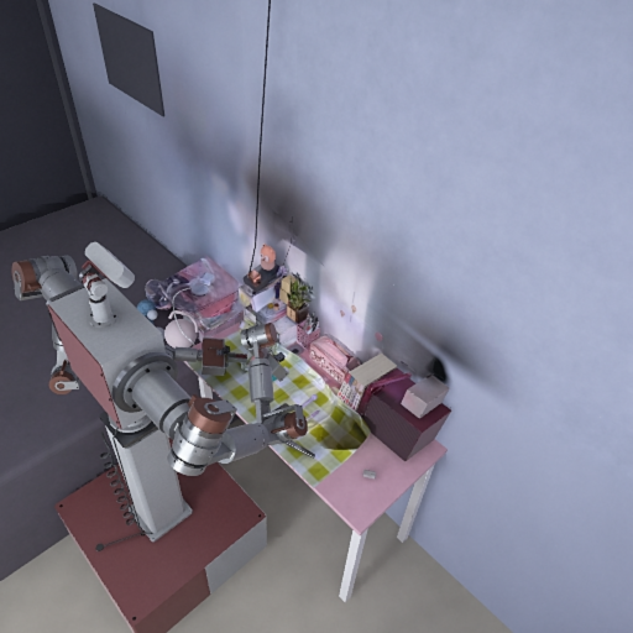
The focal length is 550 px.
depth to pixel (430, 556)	2.35 m
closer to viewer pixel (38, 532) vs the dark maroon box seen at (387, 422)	the dark maroon box seen at (387, 422)
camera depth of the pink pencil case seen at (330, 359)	2.08 m
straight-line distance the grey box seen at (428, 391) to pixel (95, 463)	1.36 m
